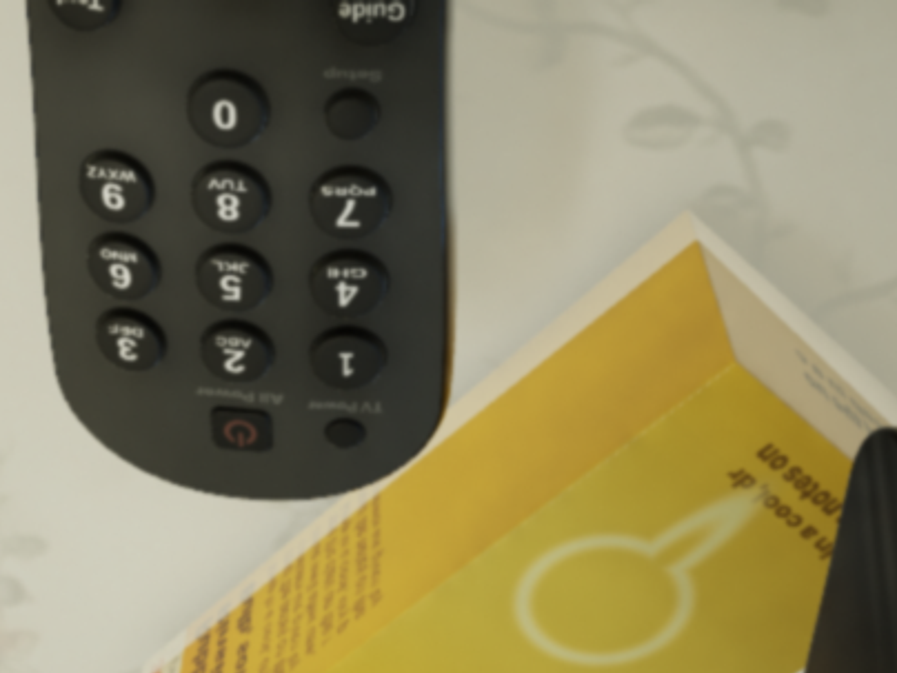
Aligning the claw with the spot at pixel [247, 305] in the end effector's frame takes 0.1 centimetres to the right and 3.0 centimetres down.
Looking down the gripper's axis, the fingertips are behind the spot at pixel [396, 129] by 8.1 centimetres.
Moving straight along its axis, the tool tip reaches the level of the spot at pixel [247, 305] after 8.4 centimetres.
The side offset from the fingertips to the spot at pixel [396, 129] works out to 1.7 centimetres to the right.
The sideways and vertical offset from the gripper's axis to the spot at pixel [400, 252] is 1.8 centimetres to the right and 2.3 centimetres down.
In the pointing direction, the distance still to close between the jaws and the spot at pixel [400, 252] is 8.3 centimetres.
